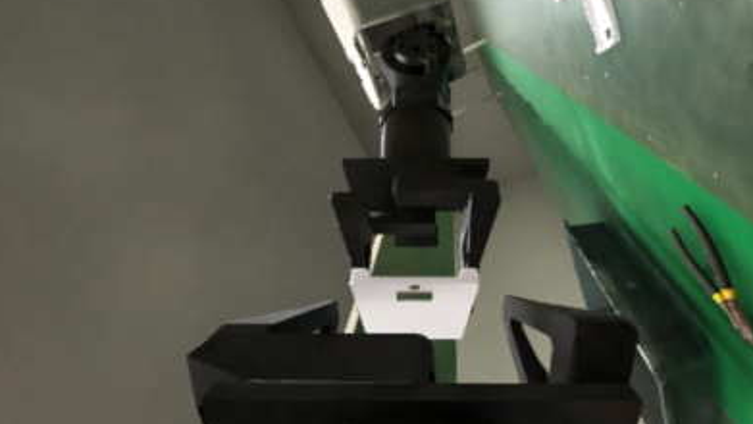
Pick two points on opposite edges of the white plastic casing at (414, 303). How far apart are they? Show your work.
Real span ≈ 6.6 cm
Endpoints: (356, 303), (473, 303)
Span in pixels = 473 - 356 = 117 px
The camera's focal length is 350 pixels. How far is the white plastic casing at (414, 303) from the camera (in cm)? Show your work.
Depth = focal length × real span / span in pixels = 350 × 6.6 / 117 = 19.7 cm
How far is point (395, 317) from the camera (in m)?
0.213
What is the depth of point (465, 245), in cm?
26.8
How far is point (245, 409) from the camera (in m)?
0.081
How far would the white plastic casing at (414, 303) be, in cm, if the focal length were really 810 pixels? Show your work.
Depth = focal length × real span / span in pixels = 810 × 6.6 / 117 = 45.7 cm
